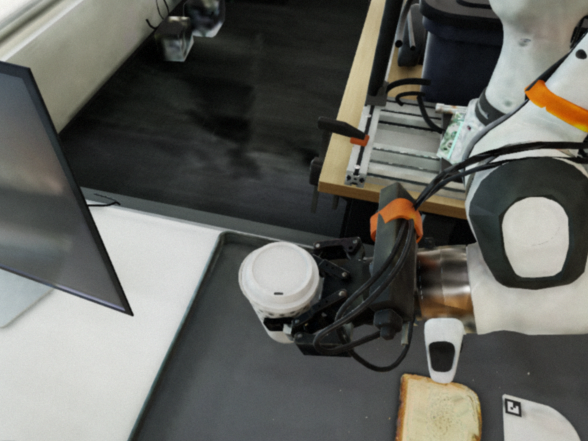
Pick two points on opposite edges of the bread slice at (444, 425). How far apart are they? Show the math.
Real span ~ 6.8 cm
Opposite edges: (417, 422), (473, 429)
Span in the image = sqrt((473 - 417)**2 + (429 - 422)**2) = 56 px
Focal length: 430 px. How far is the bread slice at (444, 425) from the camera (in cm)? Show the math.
Depth = focal length * real span / span in the image = 430 * 6.8 / 56 = 52.2 cm
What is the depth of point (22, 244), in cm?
48.8
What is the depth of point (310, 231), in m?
1.713
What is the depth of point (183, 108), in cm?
226.0
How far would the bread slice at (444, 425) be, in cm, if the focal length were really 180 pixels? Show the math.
Depth = focal length * real span / span in the image = 180 * 6.8 / 56 = 21.9 cm
